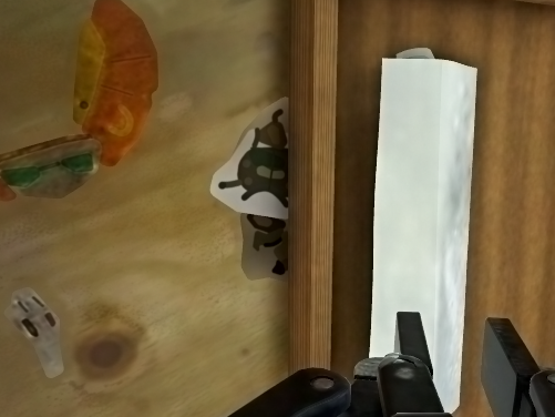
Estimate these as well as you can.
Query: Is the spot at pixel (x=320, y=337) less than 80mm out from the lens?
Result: no
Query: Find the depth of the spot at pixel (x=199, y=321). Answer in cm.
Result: 20.5cm
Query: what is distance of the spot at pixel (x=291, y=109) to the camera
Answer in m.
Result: 0.195m
